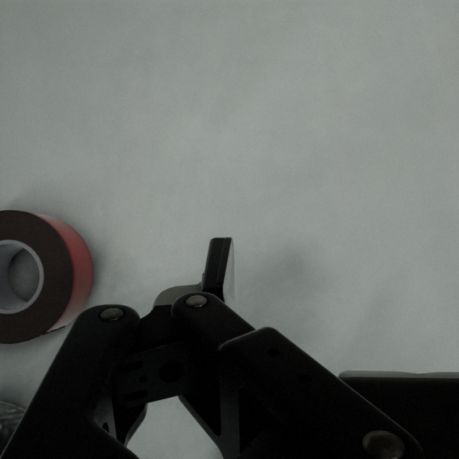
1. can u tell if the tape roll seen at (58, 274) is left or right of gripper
Left.
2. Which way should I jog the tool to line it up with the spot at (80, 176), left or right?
Left.
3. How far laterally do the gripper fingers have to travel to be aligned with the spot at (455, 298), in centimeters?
Right 5.3 centimeters.
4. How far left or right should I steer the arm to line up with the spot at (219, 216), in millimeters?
Left 47 millimeters.
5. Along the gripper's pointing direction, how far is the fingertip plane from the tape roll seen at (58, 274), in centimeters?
2.0 centimeters.
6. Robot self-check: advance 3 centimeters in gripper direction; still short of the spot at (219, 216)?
Yes.
